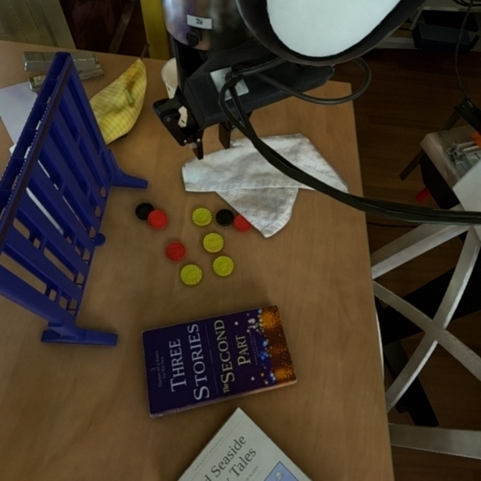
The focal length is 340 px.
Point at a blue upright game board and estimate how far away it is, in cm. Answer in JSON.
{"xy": [69, 155], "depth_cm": 40.5}
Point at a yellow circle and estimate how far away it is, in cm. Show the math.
Pixel: (188, 277)
Edges: (181, 274), (201, 274)
Apparent size = 201 - 181 = 20 px
True size ≈ 3.1 cm
Depth = focal length × true size / apparent size = 340 × 3.1 / 20 = 52.7 cm
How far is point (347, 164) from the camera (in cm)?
65.2
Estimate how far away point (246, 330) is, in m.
0.47
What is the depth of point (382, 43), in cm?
191.2
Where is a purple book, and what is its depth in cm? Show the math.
Pixel: (228, 352)
Edges: (145, 375), (286, 340)
Apparent size = √((286 - 145)² + (375 - 340)²) = 145 px
True size ≈ 19.0 cm
Depth = focal length × true size / apparent size = 340 × 19.0 / 145 = 44.6 cm
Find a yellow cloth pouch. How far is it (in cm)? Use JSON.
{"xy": [125, 99], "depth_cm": 61.5}
